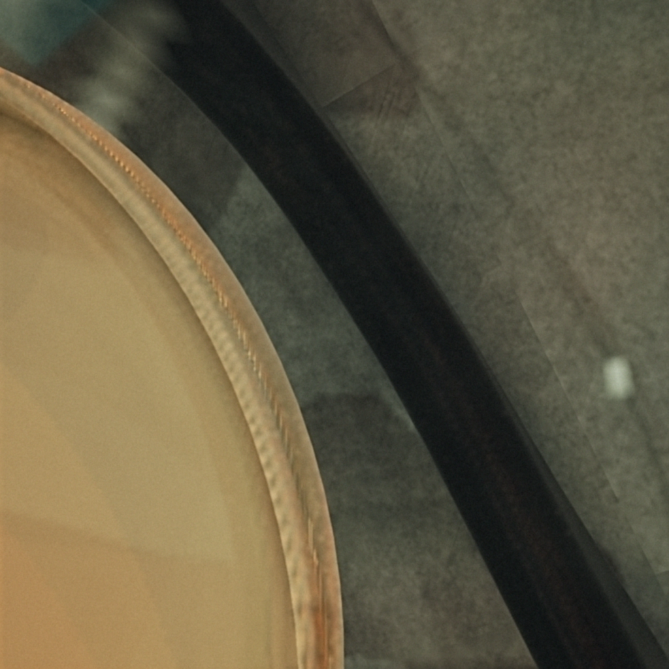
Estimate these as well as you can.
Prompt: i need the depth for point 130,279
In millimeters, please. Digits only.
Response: 124

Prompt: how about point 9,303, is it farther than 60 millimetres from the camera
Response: yes

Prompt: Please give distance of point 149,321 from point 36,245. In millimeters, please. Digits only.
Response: 24

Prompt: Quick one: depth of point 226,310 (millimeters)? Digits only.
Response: 100

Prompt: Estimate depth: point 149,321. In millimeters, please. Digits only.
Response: 123

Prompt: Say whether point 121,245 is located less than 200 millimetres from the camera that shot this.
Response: yes

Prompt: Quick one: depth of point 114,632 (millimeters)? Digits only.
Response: 126

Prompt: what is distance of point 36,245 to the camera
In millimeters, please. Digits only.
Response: 129

